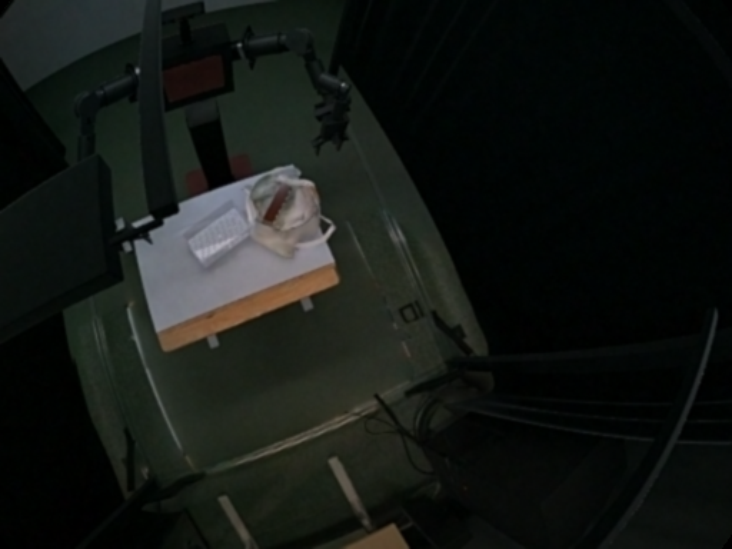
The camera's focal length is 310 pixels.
| the long brown box seen at 280,198 distance from viewpoint (cm) | 120.3 |
| far object the white ribbed container seen at 218,228 vs point 684,139 | white ribbed container seen at 218,228 |
| Euclidean the white ribbed container seen at 218,228–the long brown box seen at 280,198 (cm) | 29.3 |
| the cream cloth bag seen at 289,225 z-depth (cm) | 119.6 |
| sensor-to-point 634,236 distance (cm) | 89.7 |
